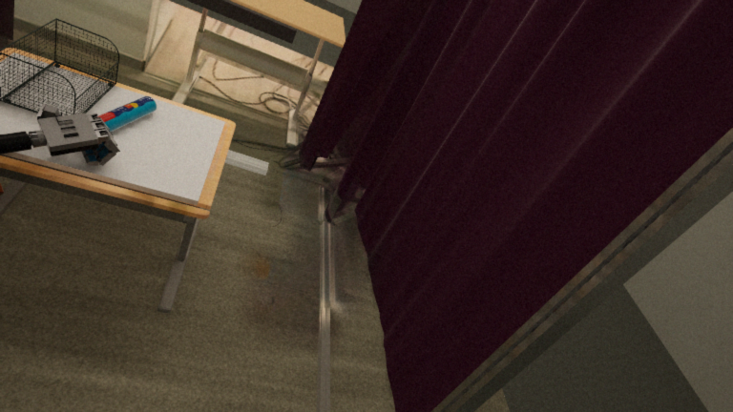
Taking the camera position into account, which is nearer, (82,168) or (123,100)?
(82,168)

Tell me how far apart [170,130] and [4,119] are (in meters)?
0.456

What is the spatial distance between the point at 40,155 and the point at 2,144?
15.4 cm

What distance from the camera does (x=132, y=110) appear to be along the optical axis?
148.8 centimetres

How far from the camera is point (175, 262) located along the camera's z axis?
1867 mm

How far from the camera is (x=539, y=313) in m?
0.778

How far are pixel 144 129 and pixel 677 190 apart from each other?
151.3 centimetres

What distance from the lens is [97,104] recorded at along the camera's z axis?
4.984 feet

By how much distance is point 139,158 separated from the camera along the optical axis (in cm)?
141.2

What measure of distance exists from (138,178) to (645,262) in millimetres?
1303

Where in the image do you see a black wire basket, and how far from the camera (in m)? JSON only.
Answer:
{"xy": [110, 86], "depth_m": 1.608}

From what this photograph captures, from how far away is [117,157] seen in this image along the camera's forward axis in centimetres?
137.4

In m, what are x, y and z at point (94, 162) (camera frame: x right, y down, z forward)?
(-0.778, -0.124, 1.279)

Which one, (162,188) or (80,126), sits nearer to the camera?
(80,126)

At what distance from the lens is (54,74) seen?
1.524 m

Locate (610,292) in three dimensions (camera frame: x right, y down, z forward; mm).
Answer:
(381, 135, 700)

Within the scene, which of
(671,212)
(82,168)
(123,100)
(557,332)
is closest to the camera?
(671,212)

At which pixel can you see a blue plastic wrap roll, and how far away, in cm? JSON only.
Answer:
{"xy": [131, 113], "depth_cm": 148.2}

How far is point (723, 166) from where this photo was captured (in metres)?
0.563
